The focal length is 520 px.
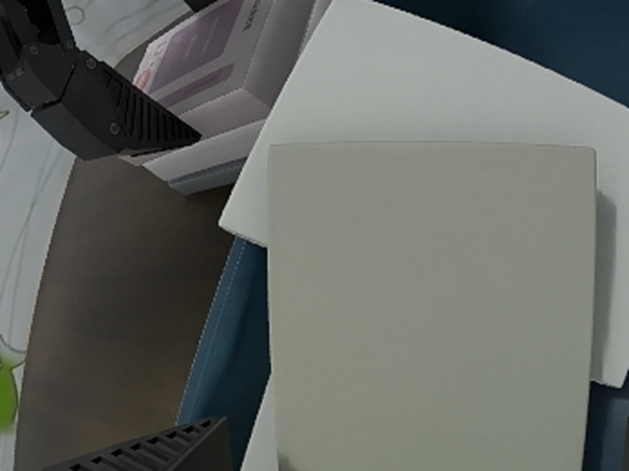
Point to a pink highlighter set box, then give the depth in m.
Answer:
[237, 85], 0.199 m

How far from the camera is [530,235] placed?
10.8 centimetres

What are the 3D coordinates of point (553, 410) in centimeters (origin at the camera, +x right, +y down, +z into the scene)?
(5.5, 4.1, 10.6)

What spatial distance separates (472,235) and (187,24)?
222mm

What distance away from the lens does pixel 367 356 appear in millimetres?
115

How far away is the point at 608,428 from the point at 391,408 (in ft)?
0.221

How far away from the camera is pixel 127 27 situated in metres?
0.483

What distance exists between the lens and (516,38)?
19.3 cm

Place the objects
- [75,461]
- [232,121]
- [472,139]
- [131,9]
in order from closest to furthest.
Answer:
[75,461]
[472,139]
[232,121]
[131,9]

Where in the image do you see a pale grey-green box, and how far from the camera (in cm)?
(407, 287), 11.4 cm

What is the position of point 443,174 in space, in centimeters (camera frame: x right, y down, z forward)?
(2.8, -1.4, 11.2)

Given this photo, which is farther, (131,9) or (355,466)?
(131,9)

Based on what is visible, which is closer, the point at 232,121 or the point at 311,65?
the point at 311,65

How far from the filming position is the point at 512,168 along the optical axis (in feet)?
0.358

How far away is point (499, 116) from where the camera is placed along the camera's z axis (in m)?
0.130

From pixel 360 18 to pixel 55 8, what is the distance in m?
0.114

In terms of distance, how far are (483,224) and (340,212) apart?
0.105 feet

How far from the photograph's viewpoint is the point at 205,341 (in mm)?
148

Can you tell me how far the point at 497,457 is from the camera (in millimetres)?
109
